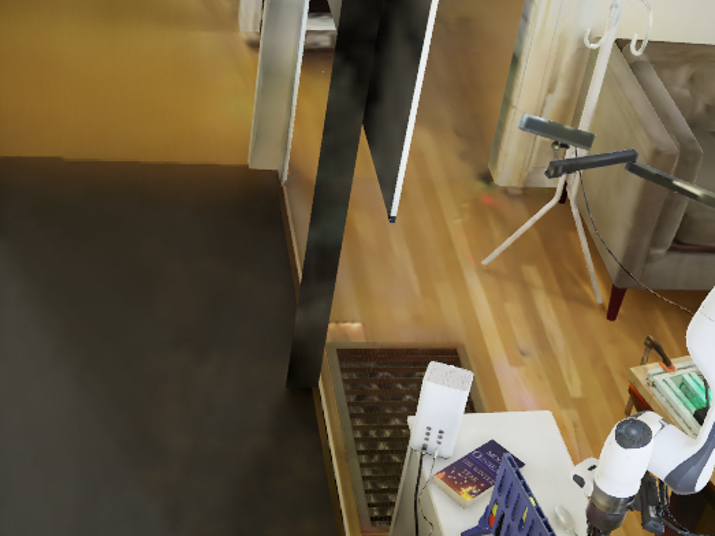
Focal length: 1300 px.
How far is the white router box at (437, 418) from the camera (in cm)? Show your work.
Physical size ≈ 21.1 cm
Endpoints: (428, 453), (451, 366)
Apparent size = √((451 − 428)² + (453 − 366)²) = 90 px
Depth = focal length × physical size / apparent size = 1300 × 21.1 / 90 = 304.8 cm
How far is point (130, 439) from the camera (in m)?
3.698
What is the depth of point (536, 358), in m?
4.271
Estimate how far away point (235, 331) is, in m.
4.129
